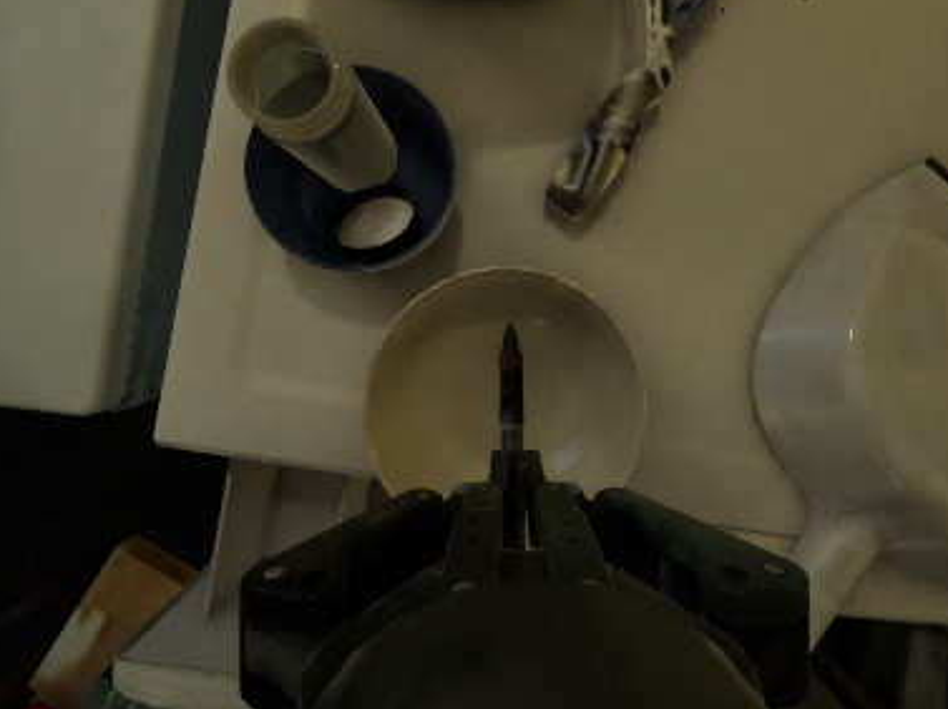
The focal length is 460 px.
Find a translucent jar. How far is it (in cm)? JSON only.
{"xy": [358, 149], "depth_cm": 22.2}
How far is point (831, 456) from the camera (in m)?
0.262
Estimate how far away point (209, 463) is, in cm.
128.3
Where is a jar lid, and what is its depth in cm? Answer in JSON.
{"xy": [375, 230], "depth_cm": 26.5}
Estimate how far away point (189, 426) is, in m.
0.280
